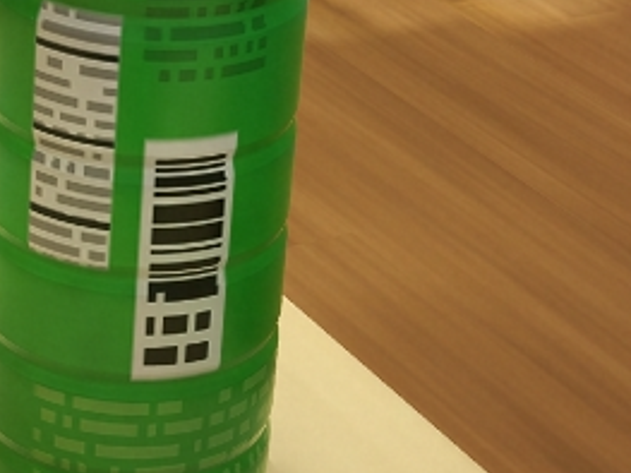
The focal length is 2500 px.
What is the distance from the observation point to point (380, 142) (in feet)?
5.781

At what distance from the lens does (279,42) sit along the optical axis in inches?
18.38

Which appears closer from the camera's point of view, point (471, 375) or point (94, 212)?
point (94, 212)

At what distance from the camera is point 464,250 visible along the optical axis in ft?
5.339

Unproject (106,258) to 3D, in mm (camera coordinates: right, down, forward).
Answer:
(-39, 4, 472)

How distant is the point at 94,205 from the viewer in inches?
18.42

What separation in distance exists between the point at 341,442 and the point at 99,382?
0.327 ft

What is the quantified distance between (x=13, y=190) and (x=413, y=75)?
140.6cm

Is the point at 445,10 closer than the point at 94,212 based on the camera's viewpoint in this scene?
No

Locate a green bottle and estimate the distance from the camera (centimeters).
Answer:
(116, 231), 47.0 centimeters

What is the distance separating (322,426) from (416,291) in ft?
3.272

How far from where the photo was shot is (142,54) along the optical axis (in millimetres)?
453

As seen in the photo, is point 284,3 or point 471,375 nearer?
point 284,3

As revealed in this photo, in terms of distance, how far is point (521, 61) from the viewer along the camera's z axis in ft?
6.276

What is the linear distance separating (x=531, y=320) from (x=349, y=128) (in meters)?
0.282

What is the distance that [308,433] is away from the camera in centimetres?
57.4

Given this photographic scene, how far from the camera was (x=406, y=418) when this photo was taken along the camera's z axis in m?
0.583

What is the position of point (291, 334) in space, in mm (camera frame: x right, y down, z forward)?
(-6, 24, 613)
